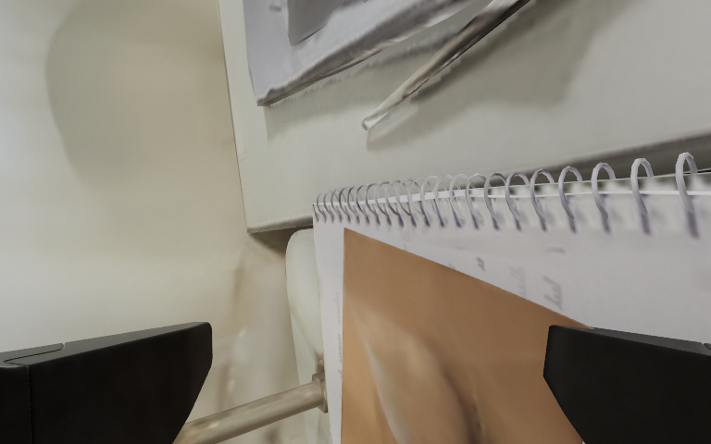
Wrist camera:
<question>Which is at a greater distance from the camera, point (346, 30) or point (182, 397)?
Options: point (346, 30) | point (182, 397)</question>
<answer>point (346, 30)</answer>
<question>please estimate depth for point (103, 359)
Options: 0.063 meters | 0.042 meters</question>
<answer>0.063 meters</answer>
<question>Which is the far one, point (593, 177) or point (97, 376)?
Options: point (593, 177) | point (97, 376)</question>
<answer>point (593, 177)</answer>
